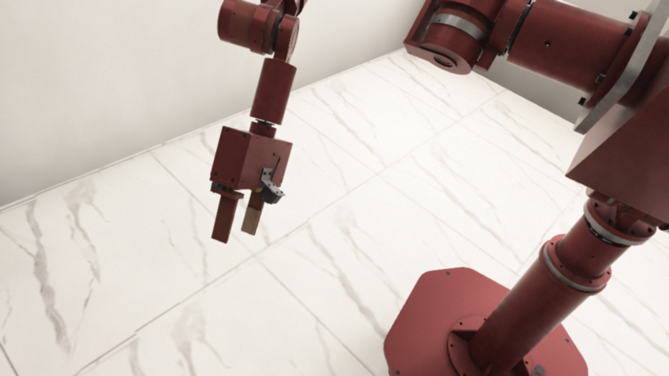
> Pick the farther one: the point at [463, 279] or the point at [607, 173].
the point at [463, 279]
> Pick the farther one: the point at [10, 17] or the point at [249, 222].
the point at [10, 17]
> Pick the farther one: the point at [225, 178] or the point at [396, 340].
the point at [396, 340]
